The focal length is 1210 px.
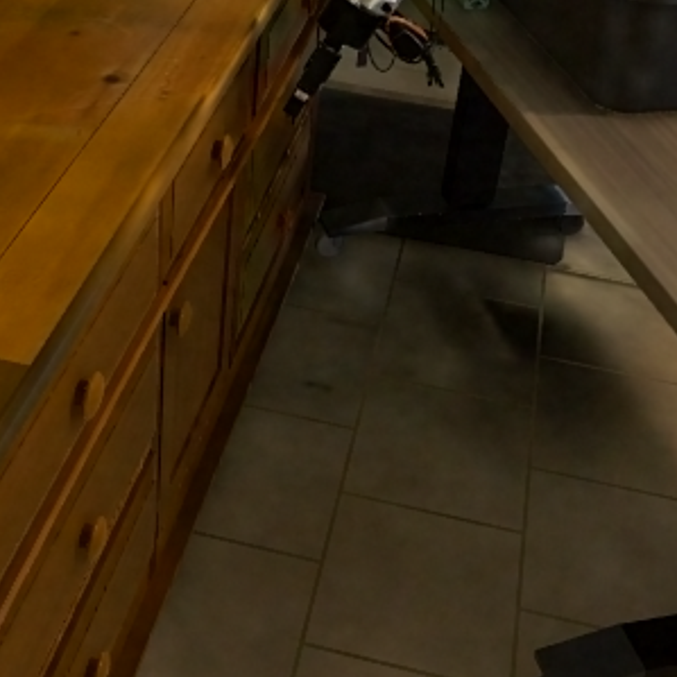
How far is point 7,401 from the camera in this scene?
0.89m

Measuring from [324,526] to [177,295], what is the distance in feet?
1.91

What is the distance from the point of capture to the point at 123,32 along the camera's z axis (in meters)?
1.37

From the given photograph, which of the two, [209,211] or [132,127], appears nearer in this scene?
[132,127]

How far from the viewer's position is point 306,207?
8.356ft

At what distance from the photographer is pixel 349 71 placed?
3093 millimetres

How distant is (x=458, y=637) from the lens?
1.83m

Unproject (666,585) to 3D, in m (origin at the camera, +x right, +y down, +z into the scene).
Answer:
(0.503, 0.375, 1.953)

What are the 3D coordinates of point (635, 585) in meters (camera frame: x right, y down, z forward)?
(0.453, 0.374, 1.946)

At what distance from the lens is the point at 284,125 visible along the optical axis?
6.738 feet

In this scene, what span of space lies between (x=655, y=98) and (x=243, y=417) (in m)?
0.92

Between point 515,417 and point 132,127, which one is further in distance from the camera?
point 515,417

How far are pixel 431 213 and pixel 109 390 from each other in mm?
1271

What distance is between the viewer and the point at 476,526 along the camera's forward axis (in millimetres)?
2000

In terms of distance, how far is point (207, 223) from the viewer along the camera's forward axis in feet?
5.17

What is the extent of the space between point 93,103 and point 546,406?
123.6cm

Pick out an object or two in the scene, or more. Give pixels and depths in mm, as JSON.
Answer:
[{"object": "dark tub", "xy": [650, 48], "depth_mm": 1507}]

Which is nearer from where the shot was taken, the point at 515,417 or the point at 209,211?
the point at 209,211
